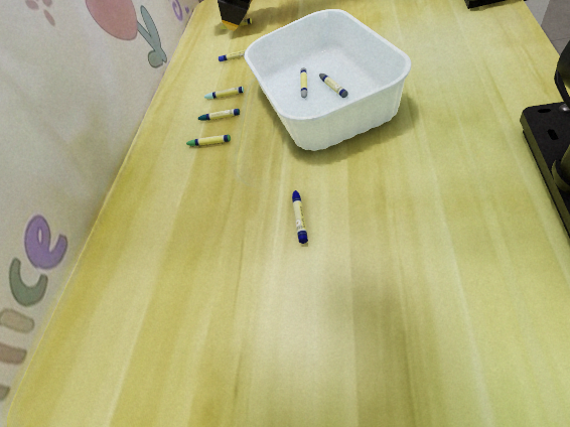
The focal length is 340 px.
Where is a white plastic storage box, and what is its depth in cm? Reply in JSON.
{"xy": [327, 41], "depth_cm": 55.8}
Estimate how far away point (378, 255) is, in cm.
33.3
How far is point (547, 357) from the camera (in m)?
0.247
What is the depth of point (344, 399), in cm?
27.1
